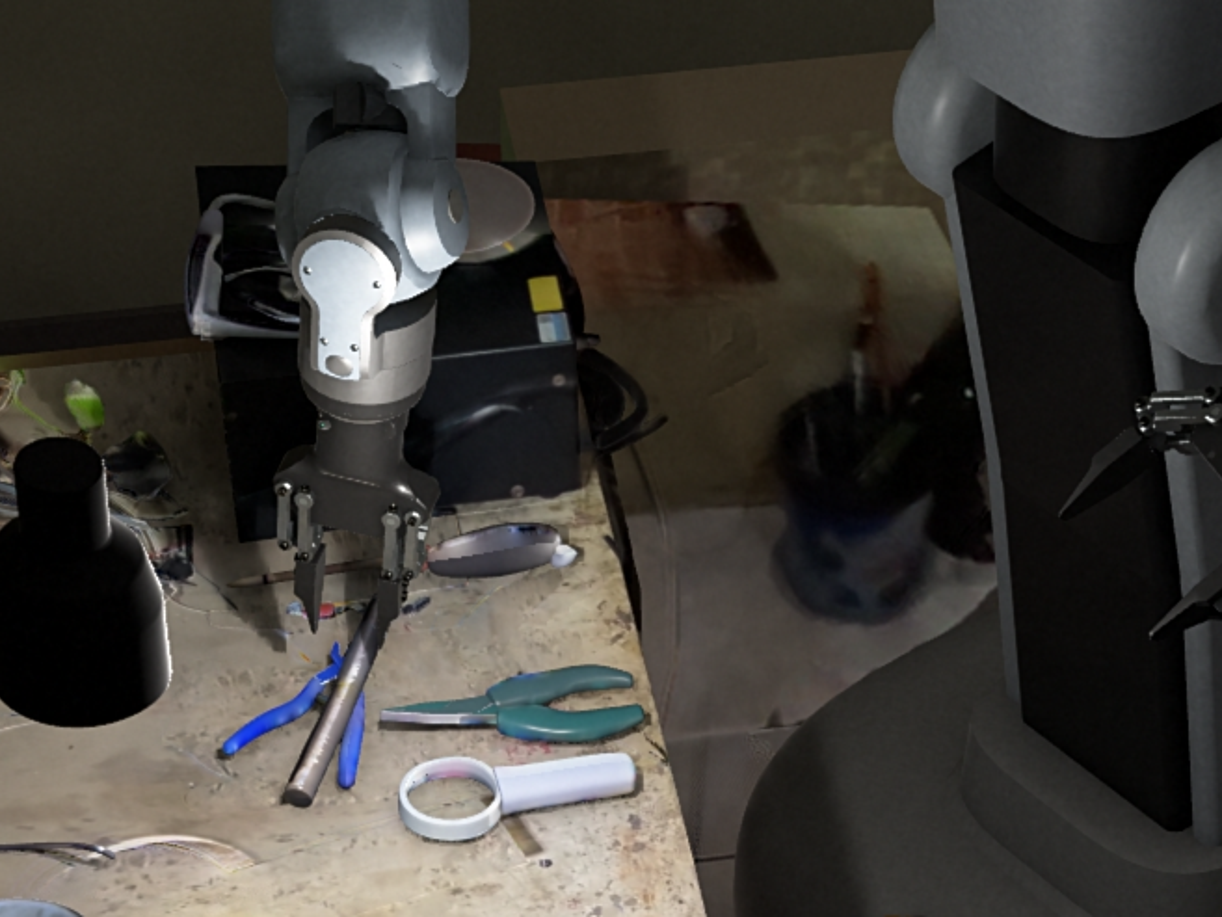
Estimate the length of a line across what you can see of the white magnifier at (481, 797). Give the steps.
Real size ≈ 12.9 cm
Edges: (398, 800), (620, 794)
Apparent size = √((620 − 398)² + (800 − 794)²) = 222 px
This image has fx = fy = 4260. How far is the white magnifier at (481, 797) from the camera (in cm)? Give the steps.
Distance = focal length × real size / apparent size = 4260 × 12.9 / 222 = 247.5 cm
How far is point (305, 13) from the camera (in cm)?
231.0
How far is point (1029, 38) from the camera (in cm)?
244.1
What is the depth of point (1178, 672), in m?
2.74
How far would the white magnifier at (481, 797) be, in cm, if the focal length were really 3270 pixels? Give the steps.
Distance = focal length × real size / apparent size = 3270 × 12.9 / 222 = 190.0 cm
